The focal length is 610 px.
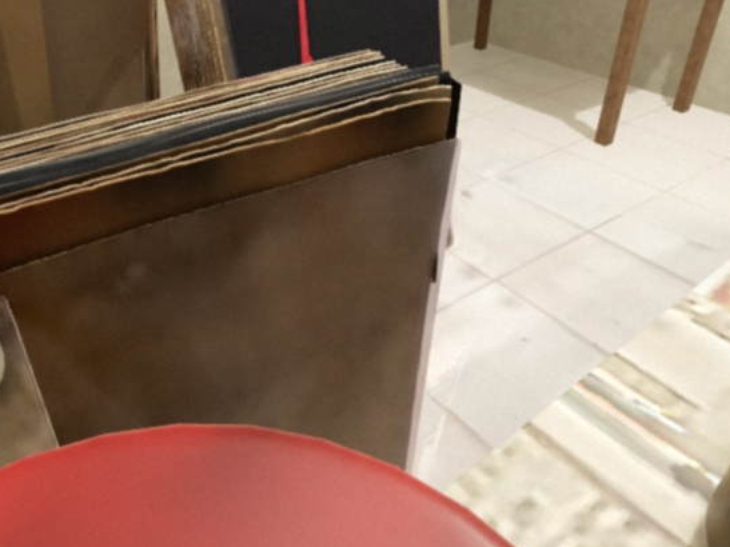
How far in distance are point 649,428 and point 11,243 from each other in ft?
1.34

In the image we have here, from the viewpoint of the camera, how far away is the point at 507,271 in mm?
1706

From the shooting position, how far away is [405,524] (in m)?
0.07

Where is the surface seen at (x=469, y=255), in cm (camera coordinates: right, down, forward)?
(29.1, -5.8, 176.3)

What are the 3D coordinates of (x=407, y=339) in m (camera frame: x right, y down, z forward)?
(0.051, 0.079, 0.774)

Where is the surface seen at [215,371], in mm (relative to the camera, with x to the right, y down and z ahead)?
(-151, 96, 610)

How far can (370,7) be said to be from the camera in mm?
1351

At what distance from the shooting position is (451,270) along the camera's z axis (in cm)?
170.5

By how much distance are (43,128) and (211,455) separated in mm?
523

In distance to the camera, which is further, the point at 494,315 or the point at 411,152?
the point at 494,315

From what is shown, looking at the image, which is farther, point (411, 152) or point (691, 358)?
point (411, 152)

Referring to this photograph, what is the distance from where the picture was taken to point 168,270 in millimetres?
502

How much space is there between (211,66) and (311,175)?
0.84 m

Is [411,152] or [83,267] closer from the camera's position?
[83,267]

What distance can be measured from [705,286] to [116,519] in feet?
1.27

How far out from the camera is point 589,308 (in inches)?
62.54

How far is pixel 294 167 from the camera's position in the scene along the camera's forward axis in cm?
52.2

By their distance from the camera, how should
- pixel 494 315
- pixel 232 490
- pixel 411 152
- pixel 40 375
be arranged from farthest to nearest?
pixel 494 315
pixel 411 152
pixel 40 375
pixel 232 490

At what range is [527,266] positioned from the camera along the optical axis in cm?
172.8

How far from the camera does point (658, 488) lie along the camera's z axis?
271 millimetres

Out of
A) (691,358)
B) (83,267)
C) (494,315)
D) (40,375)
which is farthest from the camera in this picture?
(494,315)

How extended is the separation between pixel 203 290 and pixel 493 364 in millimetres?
1003
